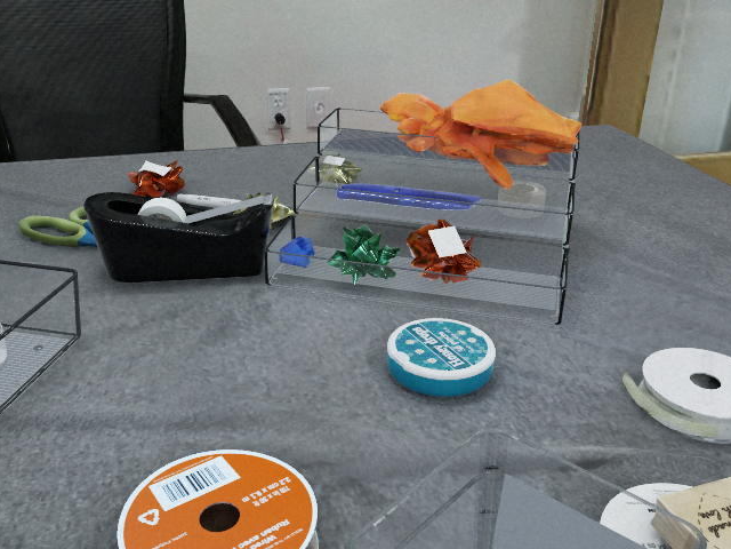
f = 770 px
- Give me the direct distance from the orange cloth at (487, 106) to the black tape dispenser at (206, 252). Give it in centimetres.
= 30.0
- Which would the camera see as farther away: the spot at (432, 422) or the orange cloth at (487, 106)?
= orange cloth at (487, 106)
- What is the distance between the camera and the spot at (268, 65) in centimetres?
= 215.9
- Quick one: the black tape dispenser at (206, 252) nearer the lens than the spot at (393, 355)?
= no
- Depth to the orange-red gift bow at (439, 256), please. Give it in centimetres.
= 64.6
- What is the depth value of the spot at (524, 111) in centimetres?
= 72.0
- need distance the orange-red gift bow at (439, 256) to the spot at (167, 295)
Give it in centimetres.
= 23.2
